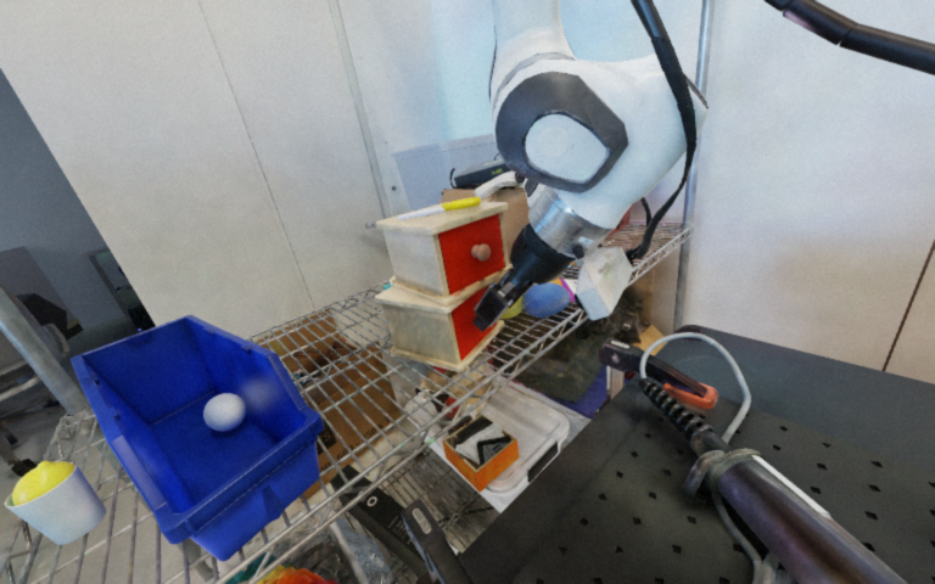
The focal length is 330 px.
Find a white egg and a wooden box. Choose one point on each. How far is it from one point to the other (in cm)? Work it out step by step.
White egg: pixel (223, 414), depth ≈ 42.5 cm
Wooden box: pixel (434, 254), depth ≈ 44.0 cm
Gap in the image plane ≈ 33.7 cm
Depth gap = 44.0 − 42.5 = 1.5 cm
Straight-line distance = √(gap in the image plane² + depth gap²) = √(33.7² + 1.5²) = 33.7 cm
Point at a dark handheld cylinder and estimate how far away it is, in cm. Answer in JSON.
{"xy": [815, 556], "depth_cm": 17.2}
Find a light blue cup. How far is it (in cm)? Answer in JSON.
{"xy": [80, 507], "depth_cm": 34.0}
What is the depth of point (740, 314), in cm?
102.7
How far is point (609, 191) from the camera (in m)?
0.31
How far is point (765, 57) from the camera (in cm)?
79.2
